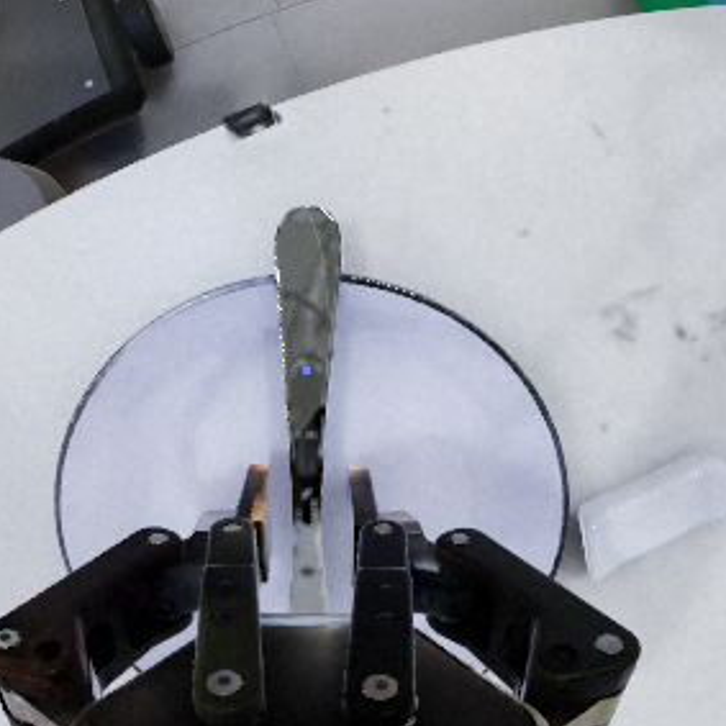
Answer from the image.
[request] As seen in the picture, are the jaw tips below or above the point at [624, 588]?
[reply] above
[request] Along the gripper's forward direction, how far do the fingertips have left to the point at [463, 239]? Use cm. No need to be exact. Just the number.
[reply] 4
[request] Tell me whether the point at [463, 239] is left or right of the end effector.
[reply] right
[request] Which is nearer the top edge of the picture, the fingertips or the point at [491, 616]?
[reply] the fingertips
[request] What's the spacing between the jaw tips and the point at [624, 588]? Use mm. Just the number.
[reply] 166
